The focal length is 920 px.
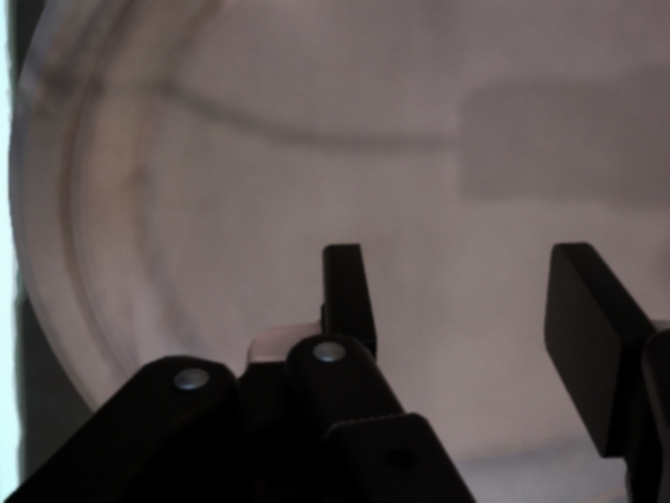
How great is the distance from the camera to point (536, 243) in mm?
244

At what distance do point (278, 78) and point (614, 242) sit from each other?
98 mm

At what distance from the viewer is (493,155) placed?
0.762 feet

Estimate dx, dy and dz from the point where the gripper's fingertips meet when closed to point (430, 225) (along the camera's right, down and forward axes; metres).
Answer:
(0.003, -0.014, 0.070)

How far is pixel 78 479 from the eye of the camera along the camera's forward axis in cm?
10.0

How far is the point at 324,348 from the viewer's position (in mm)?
124

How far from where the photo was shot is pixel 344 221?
242 mm

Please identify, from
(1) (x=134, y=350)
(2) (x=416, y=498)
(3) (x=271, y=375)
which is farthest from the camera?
(1) (x=134, y=350)

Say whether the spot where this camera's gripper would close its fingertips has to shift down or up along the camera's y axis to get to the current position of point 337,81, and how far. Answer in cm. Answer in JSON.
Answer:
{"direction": "up", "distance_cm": 4.8}

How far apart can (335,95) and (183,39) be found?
0.039 meters

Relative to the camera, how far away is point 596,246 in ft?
0.802

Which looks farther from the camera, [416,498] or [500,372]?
[500,372]

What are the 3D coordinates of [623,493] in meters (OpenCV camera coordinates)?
(0.083, 0.070, 0.268)

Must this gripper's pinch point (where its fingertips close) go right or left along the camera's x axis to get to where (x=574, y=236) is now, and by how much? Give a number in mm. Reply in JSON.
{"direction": "right", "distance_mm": 41}

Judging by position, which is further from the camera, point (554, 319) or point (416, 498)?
point (554, 319)

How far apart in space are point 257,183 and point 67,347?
0.067 metres

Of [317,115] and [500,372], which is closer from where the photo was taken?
[317,115]

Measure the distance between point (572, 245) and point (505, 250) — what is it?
0.081 m

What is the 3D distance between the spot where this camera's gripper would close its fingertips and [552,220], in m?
0.078

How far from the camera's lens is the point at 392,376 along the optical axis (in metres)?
0.266

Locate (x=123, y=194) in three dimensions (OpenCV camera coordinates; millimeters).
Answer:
(-54, -15, 235)

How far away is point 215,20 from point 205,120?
0.026 meters

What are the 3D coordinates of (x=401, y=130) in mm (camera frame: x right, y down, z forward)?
(16, -30, 229)

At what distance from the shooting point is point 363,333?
13.5 cm

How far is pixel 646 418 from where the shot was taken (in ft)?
0.425

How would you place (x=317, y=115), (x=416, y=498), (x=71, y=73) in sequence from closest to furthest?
1. (x=416, y=498)
2. (x=71, y=73)
3. (x=317, y=115)

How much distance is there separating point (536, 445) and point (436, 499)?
0.197 meters
